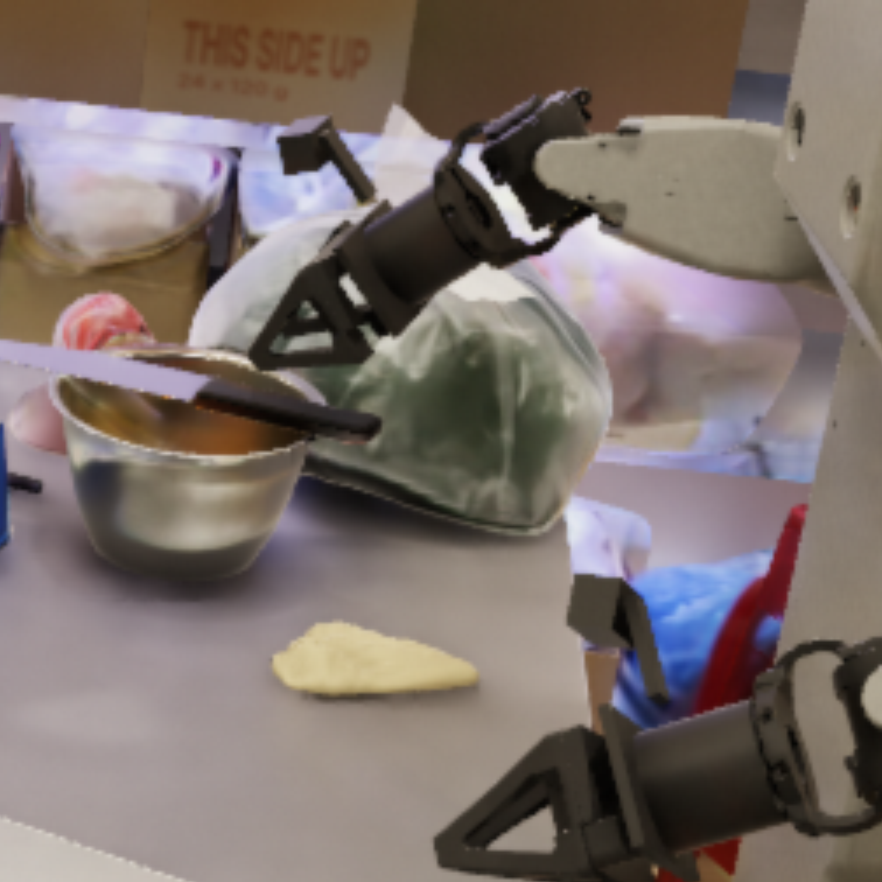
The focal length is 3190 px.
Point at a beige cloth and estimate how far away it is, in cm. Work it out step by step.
Position in the image: (358, 663)
Edges: (270, 658), (461, 658)
Span in the image = 461 - 270 = 191 px
True span: about 11.7 cm
Depth = focal length * true span / span in the image = 3190 * 11.7 / 191 = 195.4 cm
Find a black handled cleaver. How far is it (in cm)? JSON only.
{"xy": [239, 404], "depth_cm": 199.2}
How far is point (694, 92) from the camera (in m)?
3.040
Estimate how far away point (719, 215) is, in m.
1.852
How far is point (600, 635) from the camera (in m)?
1.448
